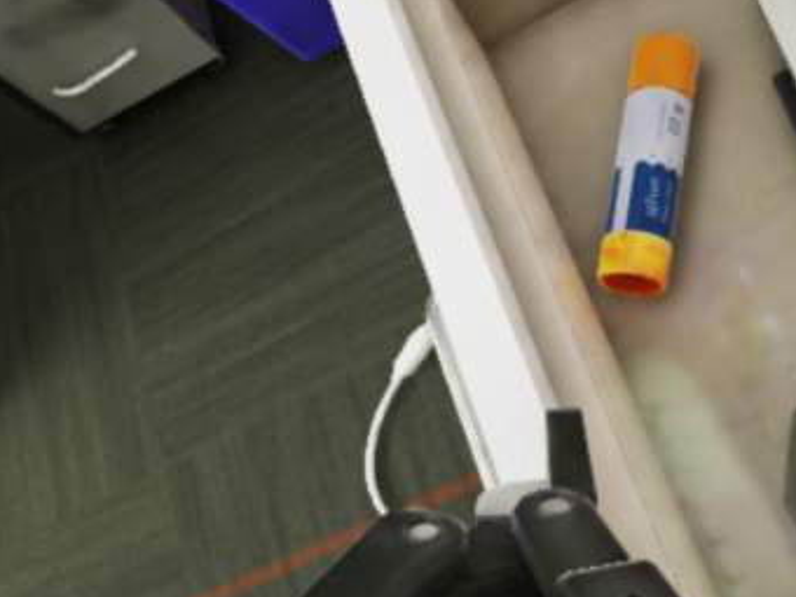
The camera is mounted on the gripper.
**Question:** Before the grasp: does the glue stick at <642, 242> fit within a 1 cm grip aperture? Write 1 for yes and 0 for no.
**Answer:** 0

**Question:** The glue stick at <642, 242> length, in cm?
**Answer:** Around 8.2 cm long.

